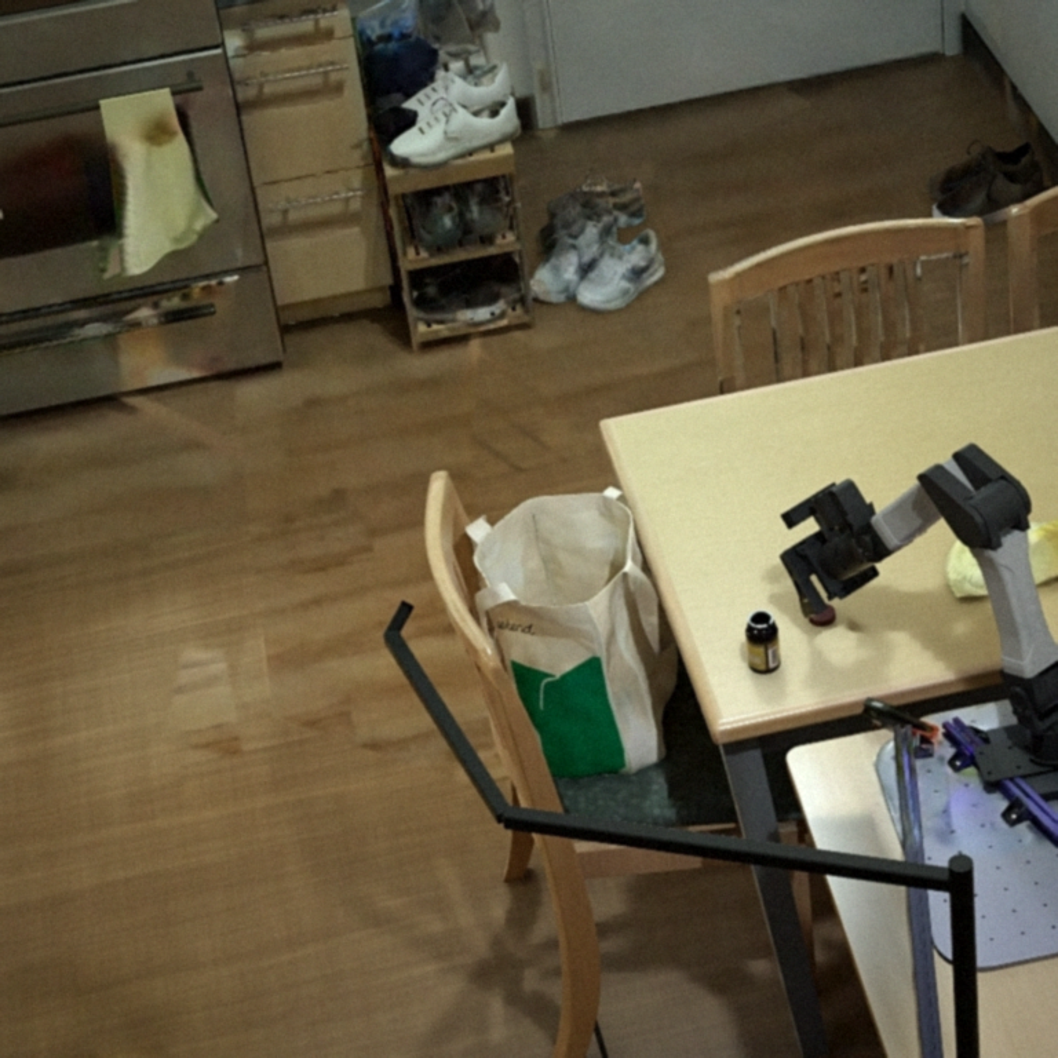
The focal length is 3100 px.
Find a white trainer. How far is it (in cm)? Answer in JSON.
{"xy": [442, 132], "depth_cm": 616.6}
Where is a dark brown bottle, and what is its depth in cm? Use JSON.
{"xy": [768, 653], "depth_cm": 438.9}
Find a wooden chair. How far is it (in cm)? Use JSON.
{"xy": [777, 270], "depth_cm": 506.1}
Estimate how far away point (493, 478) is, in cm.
609.1
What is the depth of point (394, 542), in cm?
597.1
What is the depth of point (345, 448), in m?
6.221
